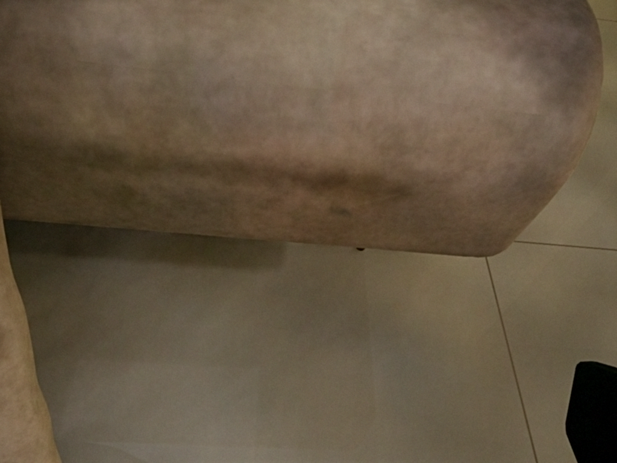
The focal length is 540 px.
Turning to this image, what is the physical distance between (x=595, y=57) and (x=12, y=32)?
1.040 feet

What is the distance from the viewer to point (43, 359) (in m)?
0.52

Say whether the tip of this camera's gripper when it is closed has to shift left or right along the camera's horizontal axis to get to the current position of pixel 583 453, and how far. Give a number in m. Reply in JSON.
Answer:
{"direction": "right", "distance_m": 0.050}

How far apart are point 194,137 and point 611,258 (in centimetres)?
62.8

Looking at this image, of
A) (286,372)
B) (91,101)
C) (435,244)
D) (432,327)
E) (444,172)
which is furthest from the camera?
(432,327)

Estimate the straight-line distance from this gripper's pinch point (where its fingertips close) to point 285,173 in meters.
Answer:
0.24

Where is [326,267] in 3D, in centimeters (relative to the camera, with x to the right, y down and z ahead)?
(2.2, 4.3, 63.8)

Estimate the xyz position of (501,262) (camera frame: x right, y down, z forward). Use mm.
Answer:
(245, 39, 681)

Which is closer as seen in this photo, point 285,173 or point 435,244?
point 285,173

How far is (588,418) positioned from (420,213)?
27.9cm

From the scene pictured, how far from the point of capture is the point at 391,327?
0.60 metres

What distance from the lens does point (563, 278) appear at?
0.68 m

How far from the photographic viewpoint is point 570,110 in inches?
12.13

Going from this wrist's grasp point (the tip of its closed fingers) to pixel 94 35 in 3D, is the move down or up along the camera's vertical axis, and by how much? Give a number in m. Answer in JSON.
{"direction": "up", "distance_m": 0.129}

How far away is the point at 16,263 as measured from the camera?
582 millimetres

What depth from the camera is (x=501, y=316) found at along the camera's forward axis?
63.1 cm

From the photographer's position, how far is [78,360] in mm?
528

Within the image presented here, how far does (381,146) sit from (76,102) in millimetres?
169

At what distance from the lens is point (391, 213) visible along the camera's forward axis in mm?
360

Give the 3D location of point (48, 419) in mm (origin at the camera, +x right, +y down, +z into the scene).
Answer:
(-175, 126, 360)

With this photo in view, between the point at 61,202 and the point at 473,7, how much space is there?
0.925ft

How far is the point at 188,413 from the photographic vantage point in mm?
513

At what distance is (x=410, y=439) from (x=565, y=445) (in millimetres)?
164

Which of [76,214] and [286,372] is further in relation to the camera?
[286,372]

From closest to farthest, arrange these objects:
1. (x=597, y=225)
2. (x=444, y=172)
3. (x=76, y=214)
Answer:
(x=444, y=172) → (x=76, y=214) → (x=597, y=225)

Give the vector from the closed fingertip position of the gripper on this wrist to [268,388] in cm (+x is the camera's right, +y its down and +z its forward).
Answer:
(-3.5, 13.0, 44.8)

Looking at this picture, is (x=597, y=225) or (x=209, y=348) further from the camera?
(x=597, y=225)
